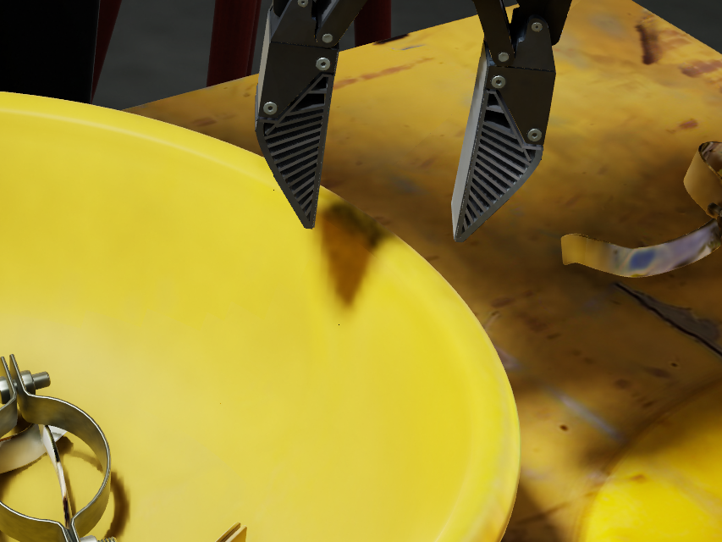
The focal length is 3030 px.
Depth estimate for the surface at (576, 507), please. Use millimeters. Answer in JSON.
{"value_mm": 1202}
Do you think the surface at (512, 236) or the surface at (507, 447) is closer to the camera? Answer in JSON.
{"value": "surface at (507, 447)"}
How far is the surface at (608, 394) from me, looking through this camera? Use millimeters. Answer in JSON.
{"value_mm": 1276}
